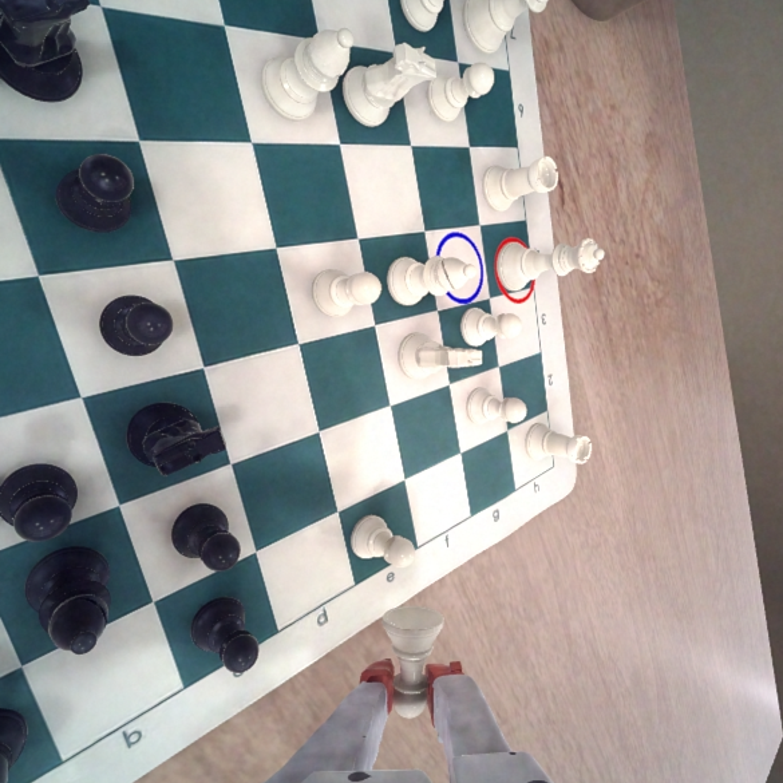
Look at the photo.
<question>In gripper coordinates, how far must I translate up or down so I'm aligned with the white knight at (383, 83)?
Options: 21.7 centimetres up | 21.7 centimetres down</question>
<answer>21.7 centimetres up</answer>
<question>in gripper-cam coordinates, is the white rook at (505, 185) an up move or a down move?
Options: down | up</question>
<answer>up</answer>
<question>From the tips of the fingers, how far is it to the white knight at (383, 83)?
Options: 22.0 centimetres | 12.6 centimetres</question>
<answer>22.0 centimetres</answer>
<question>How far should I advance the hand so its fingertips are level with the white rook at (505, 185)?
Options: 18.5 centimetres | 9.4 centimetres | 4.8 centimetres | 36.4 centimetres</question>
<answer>9.4 centimetres</answer>
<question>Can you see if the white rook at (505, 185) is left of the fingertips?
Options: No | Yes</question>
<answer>No</answer>
